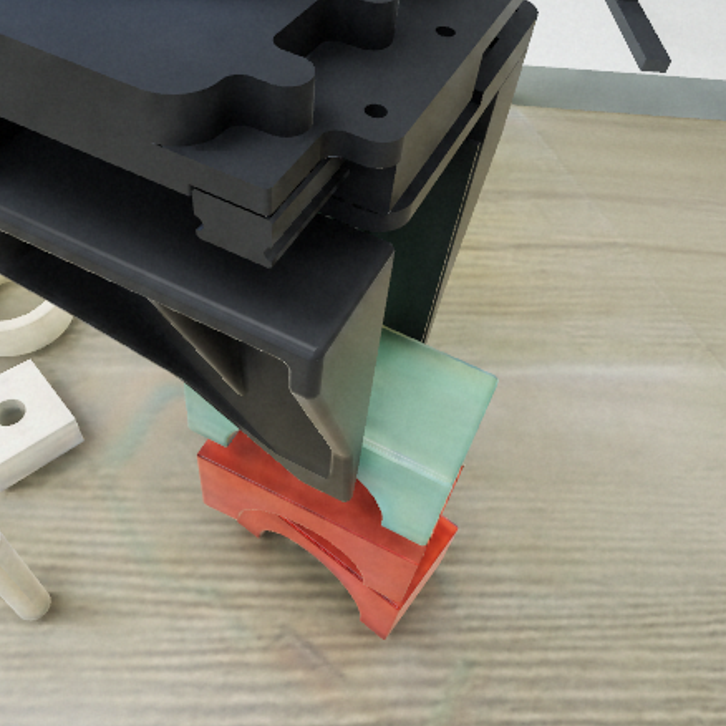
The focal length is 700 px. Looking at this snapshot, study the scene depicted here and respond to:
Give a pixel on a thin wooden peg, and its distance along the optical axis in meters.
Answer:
[20, 579], 0.179 meters

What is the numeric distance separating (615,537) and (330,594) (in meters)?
0.10

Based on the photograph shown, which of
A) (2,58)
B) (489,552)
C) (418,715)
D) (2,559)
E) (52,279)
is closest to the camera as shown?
(2,58)

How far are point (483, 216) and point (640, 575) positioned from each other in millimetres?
167

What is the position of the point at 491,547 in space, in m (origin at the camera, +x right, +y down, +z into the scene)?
(0.041, 0.059, 0.228)

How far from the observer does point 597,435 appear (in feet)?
0.84

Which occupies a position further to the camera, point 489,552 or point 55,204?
point 489,552

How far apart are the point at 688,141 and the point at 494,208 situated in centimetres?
13.2

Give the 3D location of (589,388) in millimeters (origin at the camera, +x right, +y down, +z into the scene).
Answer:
(87, 10, 269)

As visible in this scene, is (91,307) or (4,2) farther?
(91,307)

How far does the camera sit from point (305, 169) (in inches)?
2.73

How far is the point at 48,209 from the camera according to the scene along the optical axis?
8.4cm

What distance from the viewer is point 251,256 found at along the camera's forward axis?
71mm

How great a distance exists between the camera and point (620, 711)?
0.20m

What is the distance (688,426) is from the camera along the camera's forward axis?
264 millimetres

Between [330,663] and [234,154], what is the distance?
0.17 m

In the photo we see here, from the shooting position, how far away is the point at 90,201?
3.38 inches

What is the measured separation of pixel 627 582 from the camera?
0.23 metres
